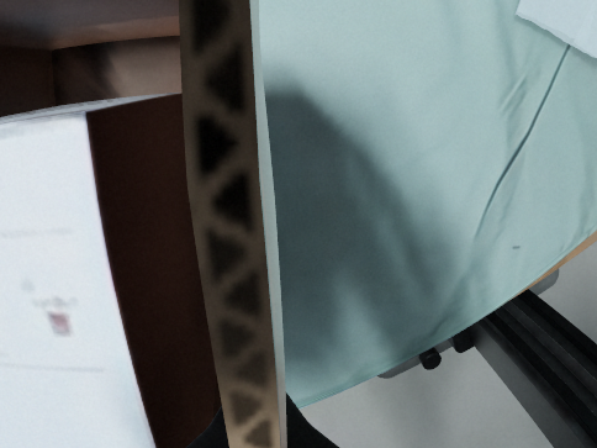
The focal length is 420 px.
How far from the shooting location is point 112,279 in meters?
0.074

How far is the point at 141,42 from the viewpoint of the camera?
179 millimetres

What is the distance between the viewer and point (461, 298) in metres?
0.351

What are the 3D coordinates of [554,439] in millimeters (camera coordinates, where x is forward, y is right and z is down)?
(415, 334, 270)

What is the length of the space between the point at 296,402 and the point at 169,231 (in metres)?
0.293

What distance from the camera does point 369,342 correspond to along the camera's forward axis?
35.5 centimetres

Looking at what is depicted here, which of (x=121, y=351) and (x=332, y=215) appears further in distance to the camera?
(x=332, y=215)

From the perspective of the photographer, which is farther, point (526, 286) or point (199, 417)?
point (526, 286)

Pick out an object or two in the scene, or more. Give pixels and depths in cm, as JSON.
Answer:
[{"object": "white folded sheet", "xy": [593, 8], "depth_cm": 26.6}]

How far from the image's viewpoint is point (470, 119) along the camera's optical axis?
11.96 inches

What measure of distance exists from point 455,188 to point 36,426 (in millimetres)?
315

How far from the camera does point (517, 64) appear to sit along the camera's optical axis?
0.295 m

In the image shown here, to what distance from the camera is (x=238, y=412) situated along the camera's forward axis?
1.03 inches

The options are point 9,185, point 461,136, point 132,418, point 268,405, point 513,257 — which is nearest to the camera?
point 268,405

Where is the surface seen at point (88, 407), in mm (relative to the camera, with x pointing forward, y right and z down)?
(83, -49, 44)

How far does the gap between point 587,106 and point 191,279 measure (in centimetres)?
36.9

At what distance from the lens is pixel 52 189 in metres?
0.066

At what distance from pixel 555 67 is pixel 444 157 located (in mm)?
139
